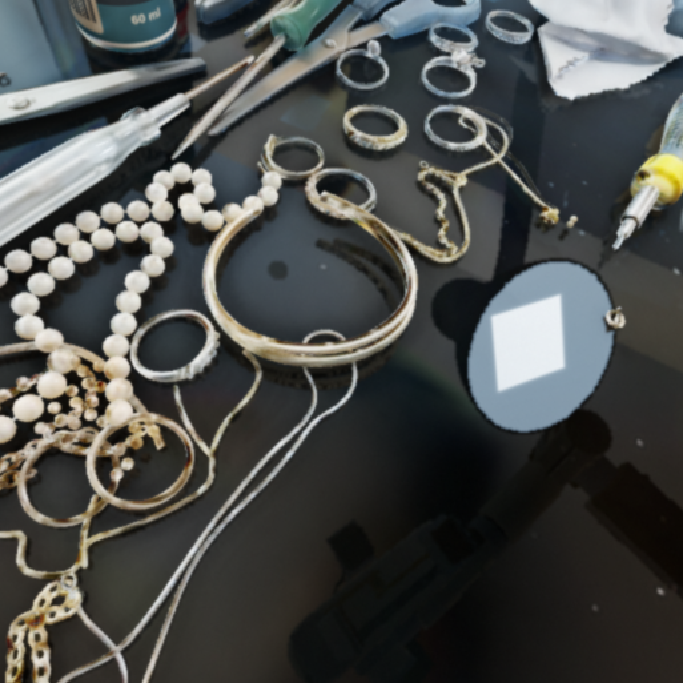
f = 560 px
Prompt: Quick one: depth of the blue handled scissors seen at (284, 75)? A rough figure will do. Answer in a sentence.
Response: From the viewpoint of this photo, the blue handled scissors seen at (284, 75) are 22 centimetres away.

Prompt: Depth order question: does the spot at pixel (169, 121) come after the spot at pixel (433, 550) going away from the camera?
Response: Yes.

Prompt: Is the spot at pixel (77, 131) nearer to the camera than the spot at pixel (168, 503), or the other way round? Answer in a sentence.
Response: Depth-wise, of the spot at pixel (168, 503) and the spot at pixel (77, 131), the nearer is the spot at pixel (168, 503).

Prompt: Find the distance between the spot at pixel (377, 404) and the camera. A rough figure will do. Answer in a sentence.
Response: The estimated depth of the spot at pixel (377, 404) from the camera is 16 centimetres.

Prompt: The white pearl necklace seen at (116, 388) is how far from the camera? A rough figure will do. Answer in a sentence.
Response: Along the camera's viewing axis, the white pearl necklace seen at (116, 388) is 15 centimetres out.

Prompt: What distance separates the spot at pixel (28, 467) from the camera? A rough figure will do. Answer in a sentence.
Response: Relative to the camera, the spot at pixel (28, 467) sits at a depth of 14 centimetres.

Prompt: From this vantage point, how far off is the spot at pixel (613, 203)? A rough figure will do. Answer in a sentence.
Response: The picture puts the spot at pixel (613, 203) at a depth of 21 centimetres.

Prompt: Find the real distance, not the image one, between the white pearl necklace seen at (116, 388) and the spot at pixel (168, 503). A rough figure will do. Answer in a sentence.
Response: The white pearl necklace seen at (116, 388) and the spot at pixel (168, 503) sit about 3 centimetres from each other.

